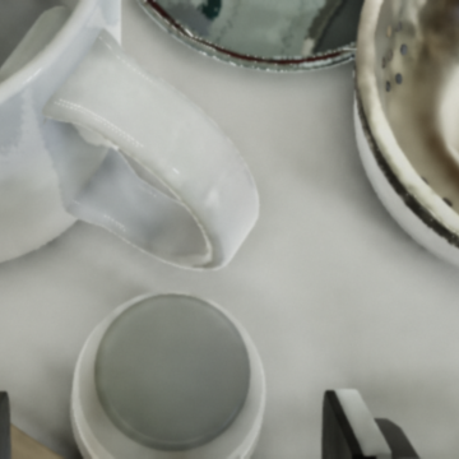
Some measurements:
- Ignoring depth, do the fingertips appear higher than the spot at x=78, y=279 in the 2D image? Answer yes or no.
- No.
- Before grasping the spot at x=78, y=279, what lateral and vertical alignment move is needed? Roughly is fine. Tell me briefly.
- About 2 centimeters to the left and 2 centimeters up.
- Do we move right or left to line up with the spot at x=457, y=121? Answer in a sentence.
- I'm going with right.
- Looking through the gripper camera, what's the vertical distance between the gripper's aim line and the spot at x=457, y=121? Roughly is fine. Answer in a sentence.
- Jog 6 centimeters up.
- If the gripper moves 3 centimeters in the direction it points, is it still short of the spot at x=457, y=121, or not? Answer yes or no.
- yes
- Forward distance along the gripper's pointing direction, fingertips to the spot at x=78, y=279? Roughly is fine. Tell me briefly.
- Roughly 5 centimeters.
